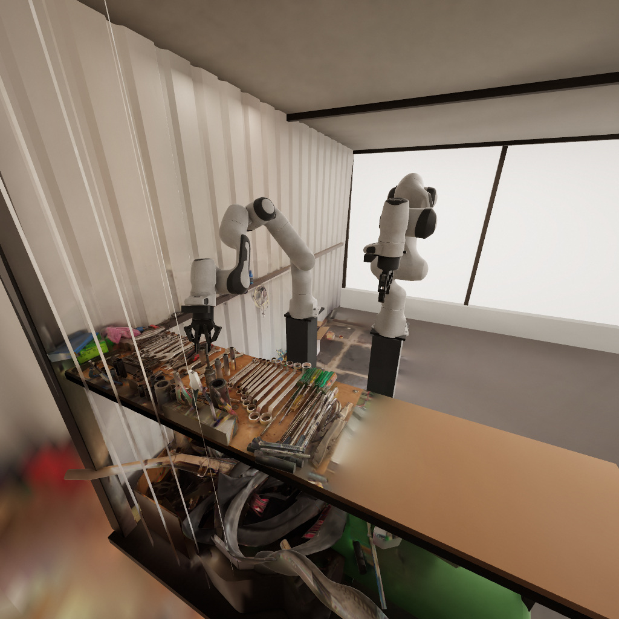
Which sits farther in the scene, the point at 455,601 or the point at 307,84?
the point at 307,84

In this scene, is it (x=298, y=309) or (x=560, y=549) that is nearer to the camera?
(x=560, y=549)

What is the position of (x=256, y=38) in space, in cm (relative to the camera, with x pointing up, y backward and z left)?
(114.1, -113.0, 22.6)

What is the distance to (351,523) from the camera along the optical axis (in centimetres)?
114.4

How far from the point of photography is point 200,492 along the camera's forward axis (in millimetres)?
1473

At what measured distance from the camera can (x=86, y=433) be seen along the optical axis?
3.868ft

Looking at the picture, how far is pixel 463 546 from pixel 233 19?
1731 millimetres

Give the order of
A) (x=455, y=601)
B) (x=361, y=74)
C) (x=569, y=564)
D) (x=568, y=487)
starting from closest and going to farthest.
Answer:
(x=569, y=564), (x=568, y=487), (x=455, y=601), (x=361, y=74)

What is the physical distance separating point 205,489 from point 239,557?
61.1 centimetres

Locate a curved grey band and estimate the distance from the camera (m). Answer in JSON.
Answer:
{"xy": [296, 515], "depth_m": 1.137}

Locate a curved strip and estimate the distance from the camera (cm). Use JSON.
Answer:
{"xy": [324, 591], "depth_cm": 85.4}

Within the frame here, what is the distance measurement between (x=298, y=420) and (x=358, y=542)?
72.5 centimetres

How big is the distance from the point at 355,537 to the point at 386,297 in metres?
1.034

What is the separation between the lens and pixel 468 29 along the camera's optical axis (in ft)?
3.454

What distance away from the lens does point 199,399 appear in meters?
0.895

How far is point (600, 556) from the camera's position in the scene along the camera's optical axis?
20.26 inches

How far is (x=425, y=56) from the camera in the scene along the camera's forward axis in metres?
1.256

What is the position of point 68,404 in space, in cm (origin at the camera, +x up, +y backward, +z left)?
(-39.0, -109.8, 99.0)

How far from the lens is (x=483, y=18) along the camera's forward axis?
38.93 inches
